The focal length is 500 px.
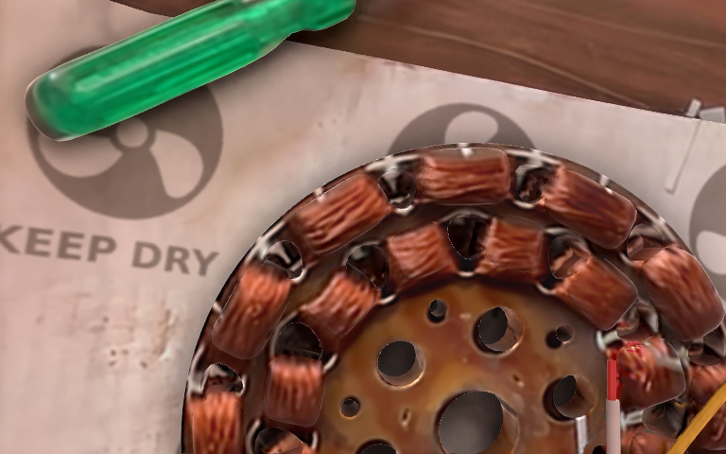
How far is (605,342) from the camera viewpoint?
0.385 feet

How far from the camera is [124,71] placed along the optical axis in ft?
0.364

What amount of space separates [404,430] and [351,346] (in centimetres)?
2.3

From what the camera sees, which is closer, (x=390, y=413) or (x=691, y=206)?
(x=390, y=413)

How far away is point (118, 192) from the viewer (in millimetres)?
123

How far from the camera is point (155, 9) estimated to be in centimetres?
12.8

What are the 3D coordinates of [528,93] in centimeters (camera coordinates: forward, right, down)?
(13.2, 4.4, -3.5)

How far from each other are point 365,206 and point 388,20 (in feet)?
0.184

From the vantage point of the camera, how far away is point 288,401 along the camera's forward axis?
0.359ft

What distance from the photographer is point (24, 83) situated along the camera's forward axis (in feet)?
0.378

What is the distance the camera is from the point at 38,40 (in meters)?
0.116

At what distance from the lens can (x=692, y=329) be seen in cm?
11.3

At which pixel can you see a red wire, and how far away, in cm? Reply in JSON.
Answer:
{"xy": [614, 411], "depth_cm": 10.7}

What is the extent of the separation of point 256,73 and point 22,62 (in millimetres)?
53

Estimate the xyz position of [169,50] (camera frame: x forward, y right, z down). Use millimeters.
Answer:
(112, -43, -40)

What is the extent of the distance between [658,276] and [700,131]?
5.0 cm

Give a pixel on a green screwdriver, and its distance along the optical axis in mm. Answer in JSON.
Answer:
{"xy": [143, 66], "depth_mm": 112}

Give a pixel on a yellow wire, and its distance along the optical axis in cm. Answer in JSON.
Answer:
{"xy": [707, 411], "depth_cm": 11.1}
